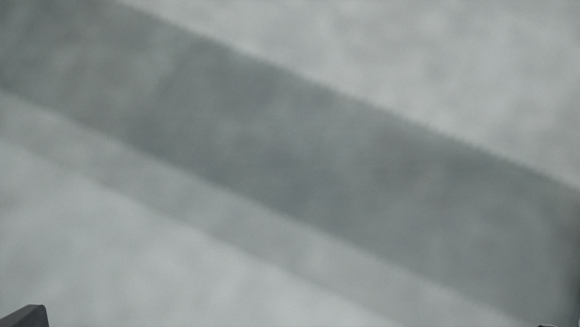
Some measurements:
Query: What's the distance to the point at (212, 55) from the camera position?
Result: 0.901m
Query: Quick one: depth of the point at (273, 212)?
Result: 0.808m
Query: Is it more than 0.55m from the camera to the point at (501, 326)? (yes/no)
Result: yes
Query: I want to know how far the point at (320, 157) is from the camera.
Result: 0.839m
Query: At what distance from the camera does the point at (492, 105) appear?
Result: 0.874m
